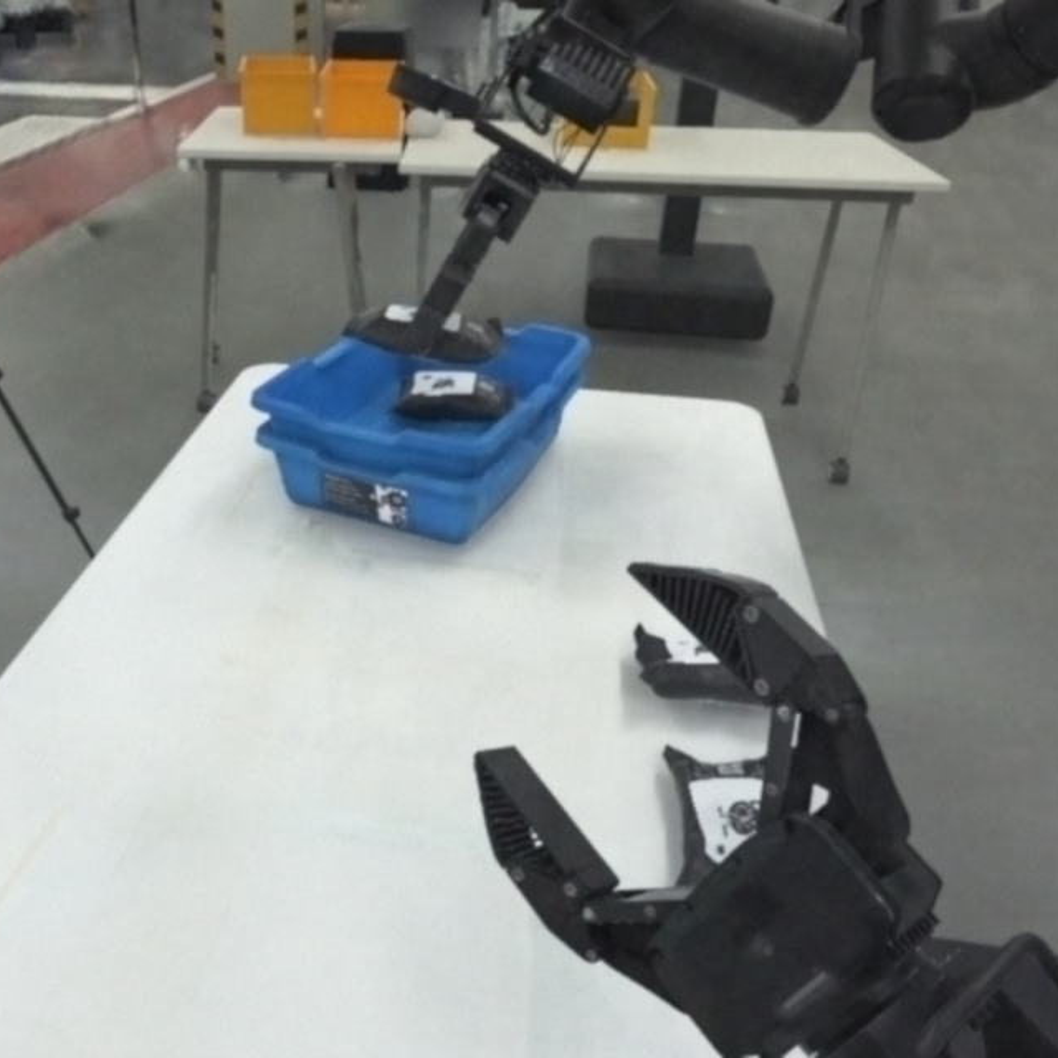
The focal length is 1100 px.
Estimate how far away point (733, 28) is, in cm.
88.6
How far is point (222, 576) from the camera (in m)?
0.951
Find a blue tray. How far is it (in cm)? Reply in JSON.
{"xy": [428, 508], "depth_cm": 97.8}
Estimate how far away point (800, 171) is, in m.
2.450
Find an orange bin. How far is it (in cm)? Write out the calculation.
Position in the image: (278, 81)
Edge pixels: (241, 95), (314, 95)
Span in the image = 314 − 241 = 73 px
True span ≈ 17.8 cm
Distance from the camera = focal length × true span ÷ span in the image = 1100 × 17.8 ÷ 73 = 268.2 cm
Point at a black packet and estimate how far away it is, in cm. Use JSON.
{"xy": [450, 343], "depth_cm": 93.2}
